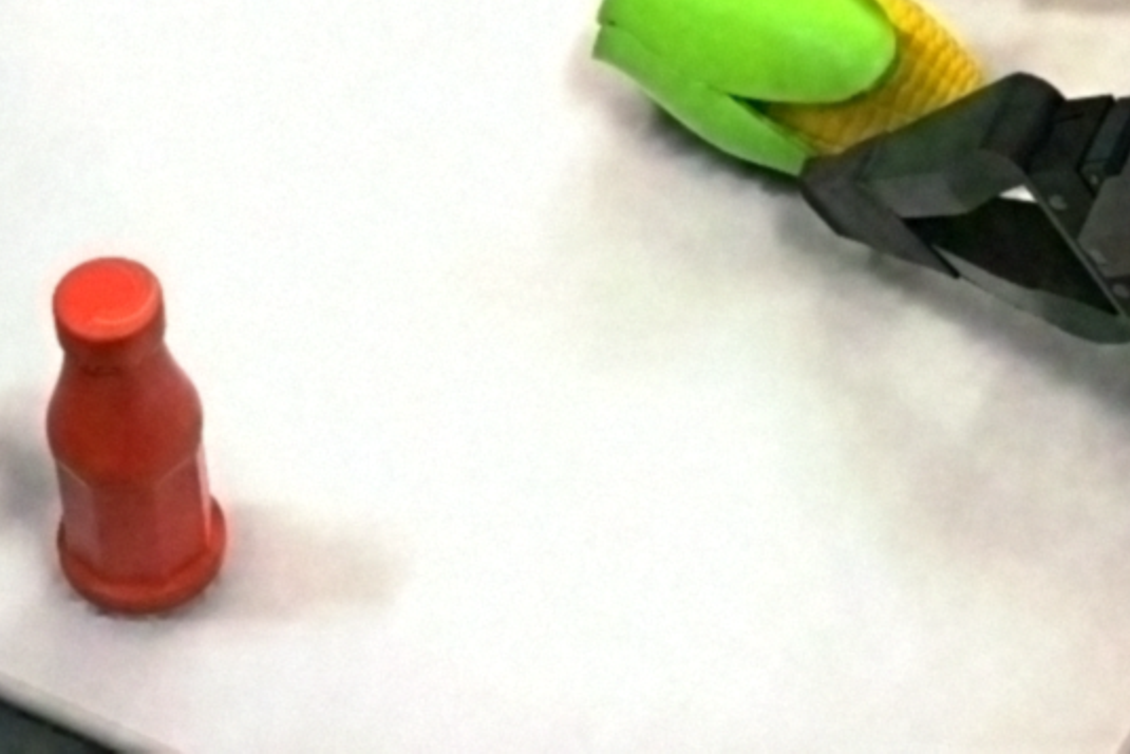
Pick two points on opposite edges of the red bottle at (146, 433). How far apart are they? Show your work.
Real size ≈ 2.8 cm
Edges: (49, 443), (202, 428)
Apparent size = √((202 − 49)² + (443 − 428)²) = 154 px
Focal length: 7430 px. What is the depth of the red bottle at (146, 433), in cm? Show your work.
Distance = focal length × real size ÷ apparent size = 7430 × 2.8 ÷ 154 = 135.1 cm
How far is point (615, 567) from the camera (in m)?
1.383
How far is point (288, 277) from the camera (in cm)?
143.3
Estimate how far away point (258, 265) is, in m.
1.436
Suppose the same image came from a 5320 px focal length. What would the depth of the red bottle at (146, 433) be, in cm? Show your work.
Distance = focal length × real size ÷ apparent size = 5320 × 2.8 ÷ 154 = 96.7 cm
